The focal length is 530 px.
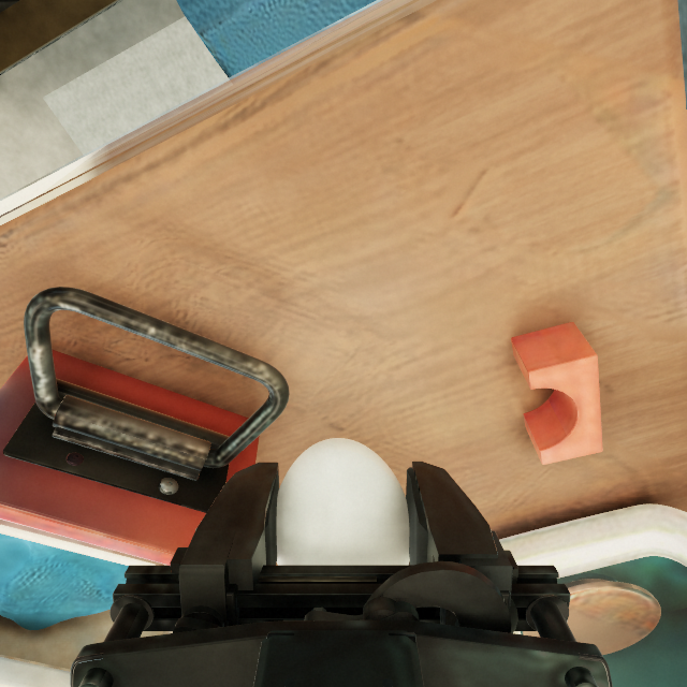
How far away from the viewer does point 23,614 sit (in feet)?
0.835

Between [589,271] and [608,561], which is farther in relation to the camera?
[608,561]

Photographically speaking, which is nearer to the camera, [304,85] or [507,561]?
[507,561]

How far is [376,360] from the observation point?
256mm

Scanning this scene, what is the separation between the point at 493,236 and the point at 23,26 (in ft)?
2.119

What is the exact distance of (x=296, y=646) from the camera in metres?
0.095

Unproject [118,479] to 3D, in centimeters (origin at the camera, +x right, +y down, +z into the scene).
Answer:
(-8.8, 5.3, 21.0)

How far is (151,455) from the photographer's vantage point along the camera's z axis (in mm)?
222

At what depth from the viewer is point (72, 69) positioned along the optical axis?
0.771 meters

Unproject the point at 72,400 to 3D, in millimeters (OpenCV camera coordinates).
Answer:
(-109, 23, 215)

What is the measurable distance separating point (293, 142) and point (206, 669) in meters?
0.168

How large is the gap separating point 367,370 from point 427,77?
0.426 feet

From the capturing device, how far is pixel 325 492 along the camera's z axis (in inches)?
5.48

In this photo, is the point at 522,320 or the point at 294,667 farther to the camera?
the point at 522,320

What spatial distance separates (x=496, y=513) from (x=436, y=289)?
6.37 inches

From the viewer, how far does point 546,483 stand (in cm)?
30.8

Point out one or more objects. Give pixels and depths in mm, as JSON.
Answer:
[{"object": "wooden drawer", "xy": [150, 449], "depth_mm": 220}, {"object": "red arch block", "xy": [556, 369], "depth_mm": 226}]

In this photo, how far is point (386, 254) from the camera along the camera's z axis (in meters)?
0.225
